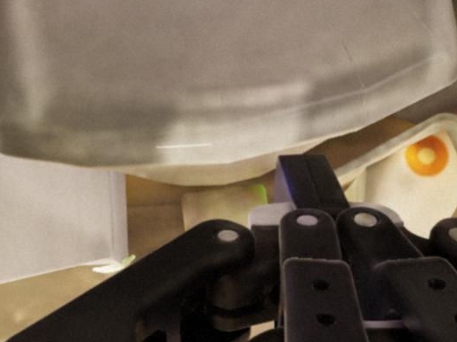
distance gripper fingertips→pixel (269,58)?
roughly 10 centimeters
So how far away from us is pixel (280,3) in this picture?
roughly 26 centimeters
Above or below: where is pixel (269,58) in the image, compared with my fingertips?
above
